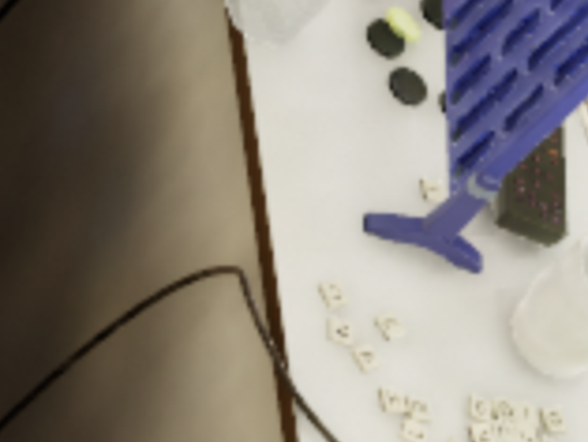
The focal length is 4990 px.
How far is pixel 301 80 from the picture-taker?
143.85 inches

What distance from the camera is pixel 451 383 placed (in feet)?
11.720

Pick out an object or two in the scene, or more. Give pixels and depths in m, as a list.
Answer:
- white mug (586, 324): 3.572 m
- blue game board (548, 5): 3.565 m

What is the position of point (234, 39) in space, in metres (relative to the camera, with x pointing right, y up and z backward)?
(-0.044, 0.133, -3.657)

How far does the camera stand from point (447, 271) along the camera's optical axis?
3.632m

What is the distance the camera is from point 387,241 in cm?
361.4

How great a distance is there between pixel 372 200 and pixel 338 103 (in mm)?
83

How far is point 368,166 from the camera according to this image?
364.5 cm

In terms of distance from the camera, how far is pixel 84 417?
374.2 cm

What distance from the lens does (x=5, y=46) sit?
398.2 centimetres

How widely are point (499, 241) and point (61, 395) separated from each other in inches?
14.23

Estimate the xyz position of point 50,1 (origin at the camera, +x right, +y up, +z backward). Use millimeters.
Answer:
(-192, 173, -3932)

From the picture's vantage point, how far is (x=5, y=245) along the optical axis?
391.0cm
